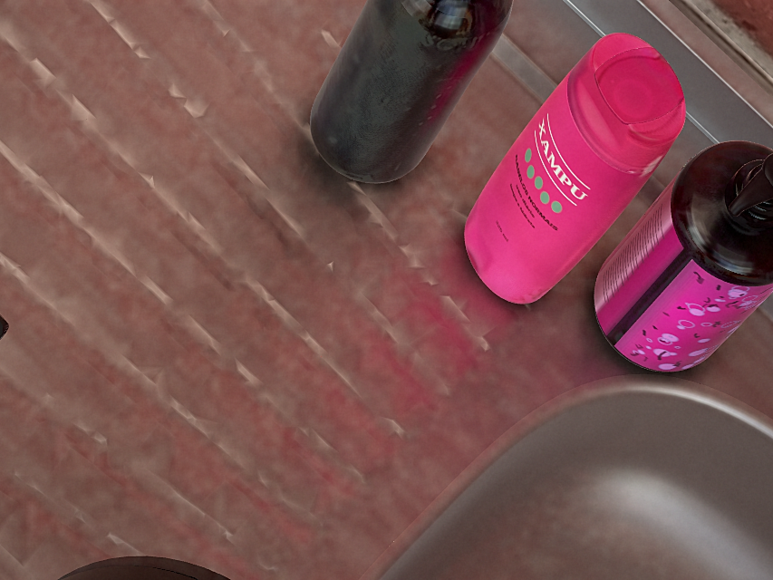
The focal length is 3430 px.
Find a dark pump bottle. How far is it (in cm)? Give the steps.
Pixel: (642, 288)
Edge pixels: (650, 206), (755, 309)
Size in the image = sqrt((755 - 650)^2 + (309 - 206)^2) = 147 px
Real size: about 7.0 cm
Depth = focal length * real size / size in the image = 3430 * 7.0 / 147 = 163.3 cm
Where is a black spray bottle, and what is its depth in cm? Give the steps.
Pixel: (418, 72)
Edge pixels: (344, 43), (457, 103)
Size in the image = sqrt((457 - 344)^2 + (103 - 43)^2) = 128 px
Real size: about 6.1 cm
Depth = focal length * real size / size in the image = 3430 * 6.1 / 128 = 163.5 cm
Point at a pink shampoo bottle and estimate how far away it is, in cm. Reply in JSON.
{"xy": [634, 111], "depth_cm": 151.0}
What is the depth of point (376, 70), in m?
1.596
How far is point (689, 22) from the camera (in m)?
1.713
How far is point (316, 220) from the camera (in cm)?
169.3
